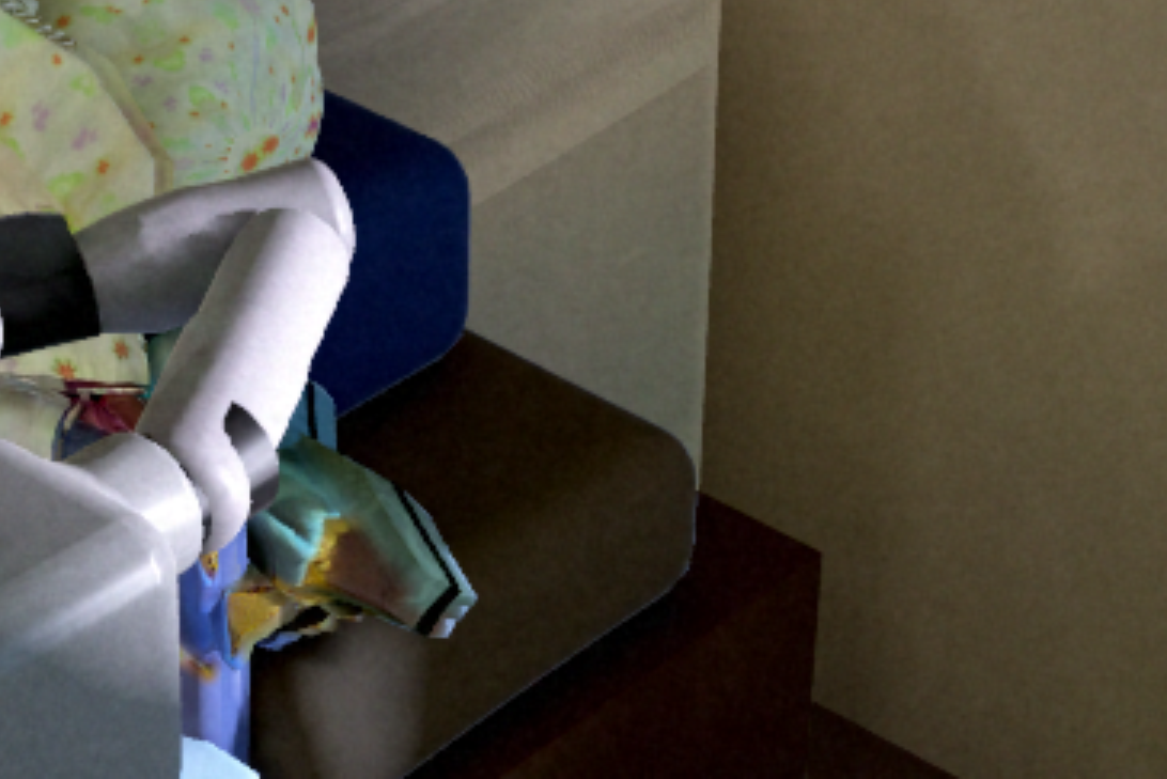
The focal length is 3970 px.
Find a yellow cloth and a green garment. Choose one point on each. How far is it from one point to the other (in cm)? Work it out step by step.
Yellow cloth: at (261, 607), depth ~ 296.1 cm
Green garment: at (363, 543), depth ~ 295.1 cm
Difference in the image plane ~ 9.1 cm
Depth difference = 296.1 - 295.1 = 1.0 cm
Distance = sqrt(difference in the image plane**2 + depth difference**2) = sqrt(9.1**2 + 1.0**2) = 9.2 cm
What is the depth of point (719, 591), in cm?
335.7
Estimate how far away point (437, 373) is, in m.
3.34
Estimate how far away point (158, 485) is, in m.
2.50
